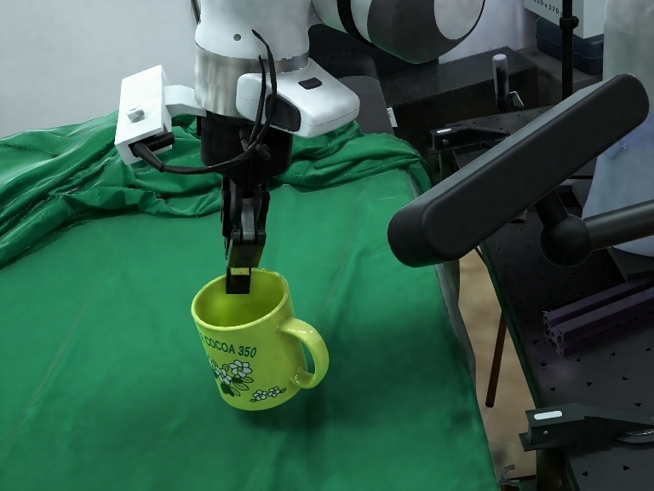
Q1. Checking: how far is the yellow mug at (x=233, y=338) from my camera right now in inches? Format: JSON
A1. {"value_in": 26.4}

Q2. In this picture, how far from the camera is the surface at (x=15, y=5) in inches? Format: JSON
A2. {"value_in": 78.2}

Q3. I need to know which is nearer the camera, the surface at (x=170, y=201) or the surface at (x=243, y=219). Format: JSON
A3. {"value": "surface at (x=243, y=219)"}

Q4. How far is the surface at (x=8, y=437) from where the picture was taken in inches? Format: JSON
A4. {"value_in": 31.0}

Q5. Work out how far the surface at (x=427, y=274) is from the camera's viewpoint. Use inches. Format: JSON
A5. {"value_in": 35.3}

